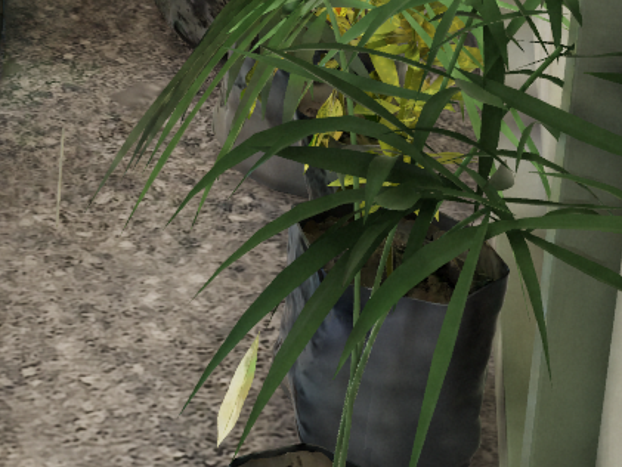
Please tell me the depth of the surface at <182, 93> as seen from the camera. 1.85 metres.
Please tell me the depth of the surface at <288, 151> as seen from the camera. 1.59 metres.
Please tell me the depth of the surface at <480, 34> as seen from the camera. 1.80 metres.
Please tell me the depth of the surface at <510, 145> as seen from the camera. 2.22 metres.
Please tell me the depth of the surface at <494, 67> as seen from the camera. 1.65 metres.
Please tell me the depth of the surface at <427, 285> as seen from the camera. 1.97 metres.
How far is the surface at <319, 89> from me, looking through this camera? 2.17 metres.
